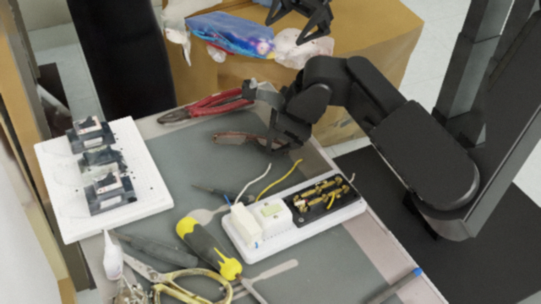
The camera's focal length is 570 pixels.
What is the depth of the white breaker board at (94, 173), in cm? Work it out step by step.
Real span ≈ 18.1 cm
Edge pixels: (47, 190), (150, 155)
Span in the image = √((150 - 47)² + (190 - 155)²) = 109 px
Depth = focal length · real span / span in the image = 570 · 18.1 / 109 = 94.7 cm
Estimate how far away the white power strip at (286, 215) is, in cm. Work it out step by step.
Real span ≈ 22.1 cm
Edge pixels: (232, 241), (352, 185)
Span in the image = √((352 - 232)² + (241 - 185)²) = 132 px
Depth = focal length · real span / span in the image = 570 · 22.1 / 132 = 95.4 cm
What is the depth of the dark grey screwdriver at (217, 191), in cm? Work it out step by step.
Real span ≈ 8.6 cm
Edge pixels: (191, 185), (237, 197)
Span in the image = √((237 - 191)² + (197 - 185)²) = 48 px
Depth = focal length · real span / span in the image = 570 · 8.6 / 48 = 102.1 cm
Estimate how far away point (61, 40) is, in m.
2.403
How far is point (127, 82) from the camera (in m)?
1.691
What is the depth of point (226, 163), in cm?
103.3
